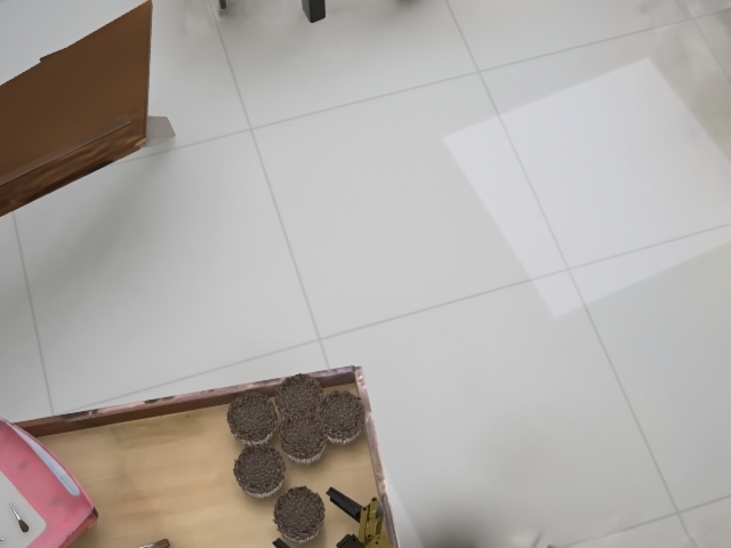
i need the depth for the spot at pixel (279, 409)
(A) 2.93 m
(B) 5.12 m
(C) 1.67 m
C
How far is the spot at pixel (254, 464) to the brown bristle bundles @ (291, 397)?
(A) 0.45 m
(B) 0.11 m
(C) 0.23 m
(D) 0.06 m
B
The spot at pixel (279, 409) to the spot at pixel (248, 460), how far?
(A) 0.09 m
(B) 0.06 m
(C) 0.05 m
A
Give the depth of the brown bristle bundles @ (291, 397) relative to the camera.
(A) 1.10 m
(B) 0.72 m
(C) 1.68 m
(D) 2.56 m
C
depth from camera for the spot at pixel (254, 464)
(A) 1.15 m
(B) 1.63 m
B
